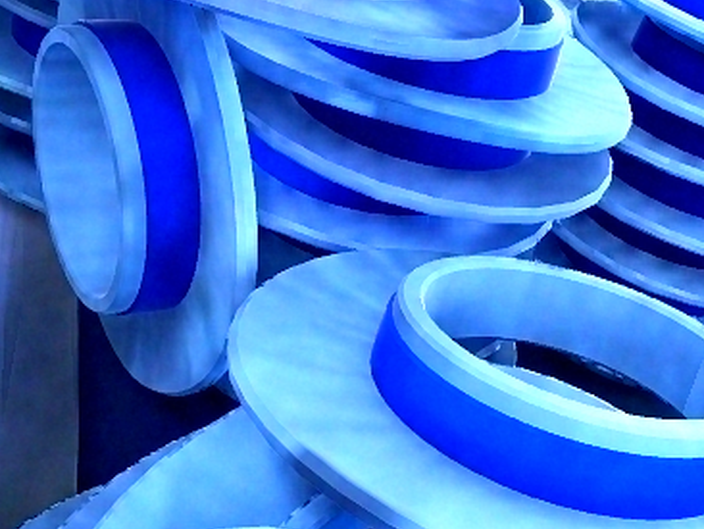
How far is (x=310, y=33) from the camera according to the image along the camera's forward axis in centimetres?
16.5

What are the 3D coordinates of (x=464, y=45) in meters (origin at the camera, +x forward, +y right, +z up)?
(0.185, 0.026, 0.050)

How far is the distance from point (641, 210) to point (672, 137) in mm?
30

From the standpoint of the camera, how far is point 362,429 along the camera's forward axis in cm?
13.4

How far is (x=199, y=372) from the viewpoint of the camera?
0.224 meters

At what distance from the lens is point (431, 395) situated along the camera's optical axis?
5.38 inches

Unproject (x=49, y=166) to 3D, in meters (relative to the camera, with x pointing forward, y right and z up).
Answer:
(0.264, -0.092, 0.030)

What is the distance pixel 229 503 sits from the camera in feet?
0.513

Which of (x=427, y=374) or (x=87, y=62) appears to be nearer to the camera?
(x=427, y=374)

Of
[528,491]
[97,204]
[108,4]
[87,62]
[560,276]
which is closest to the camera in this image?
[528,491]

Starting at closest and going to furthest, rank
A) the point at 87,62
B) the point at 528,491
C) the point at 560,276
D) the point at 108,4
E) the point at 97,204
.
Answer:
the point at 528,491
the point at 560,276
the point at 87,62
the point at 108,4
the point at 97,204

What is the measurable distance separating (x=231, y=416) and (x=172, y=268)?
0.064 metres

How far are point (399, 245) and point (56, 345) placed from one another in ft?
0.391

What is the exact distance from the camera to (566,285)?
0.622 ft

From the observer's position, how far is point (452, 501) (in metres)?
0.120

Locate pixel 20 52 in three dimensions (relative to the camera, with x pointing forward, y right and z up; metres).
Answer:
(0.326, -0.123, 0.079)

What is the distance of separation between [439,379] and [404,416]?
0.011 meters

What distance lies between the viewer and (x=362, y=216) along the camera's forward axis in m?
0.241

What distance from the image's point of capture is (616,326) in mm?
189

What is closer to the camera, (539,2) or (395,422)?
(395,422)

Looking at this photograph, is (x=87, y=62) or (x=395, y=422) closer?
(x=395, y=422)

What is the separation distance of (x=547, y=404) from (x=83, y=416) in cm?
16.9
